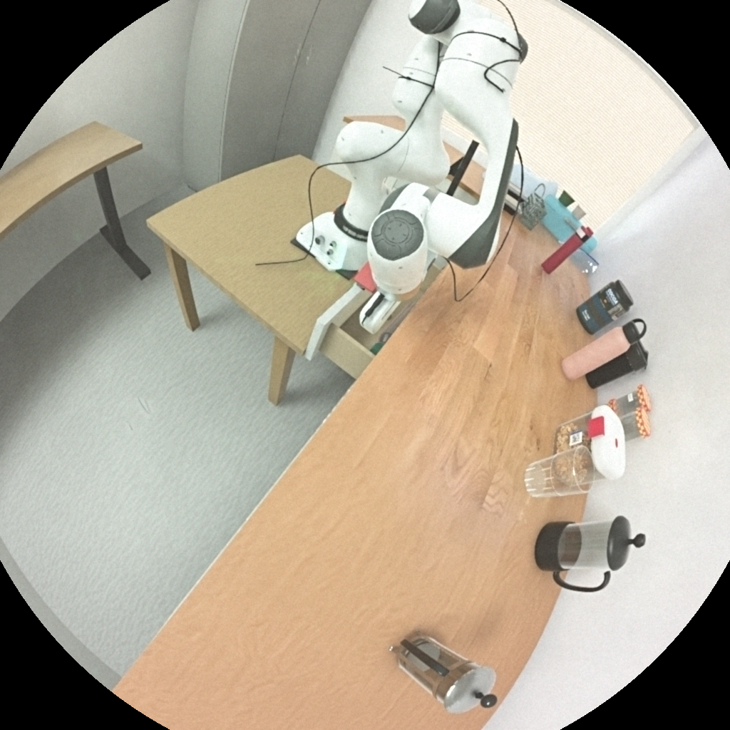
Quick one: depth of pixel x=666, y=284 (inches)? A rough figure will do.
Pixel x=666, y=284 appears at a camera distance of 23 inches.
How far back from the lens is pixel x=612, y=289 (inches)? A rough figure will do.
The distance between the camera and pixel x=612, y=289 comes out to 29 inches.
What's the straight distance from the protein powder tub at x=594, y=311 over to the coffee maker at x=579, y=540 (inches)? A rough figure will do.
A string stretched from the protein powder tub at x=594, y=311 to the coffee maker at x=579, y=540 would measure 33 inches.
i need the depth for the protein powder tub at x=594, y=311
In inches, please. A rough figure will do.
From the viewpoint of this photo, the protein powder tub at x=594, y=311 is 32 inches away.
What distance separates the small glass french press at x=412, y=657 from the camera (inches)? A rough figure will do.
The distance between the lens and the small glass french press at x=412, y=657 is 9 inches.
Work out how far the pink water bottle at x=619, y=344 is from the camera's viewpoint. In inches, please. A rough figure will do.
The z-distance from the camera to the pink water bottle at x=619, y=344 is 20 inches.
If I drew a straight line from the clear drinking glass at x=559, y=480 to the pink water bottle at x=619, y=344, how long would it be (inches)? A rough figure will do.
The Euclidean distance from the clear drinking glass at x=559, y=480 to the pink water bottle at x=619, y=344 measures 16 inches.
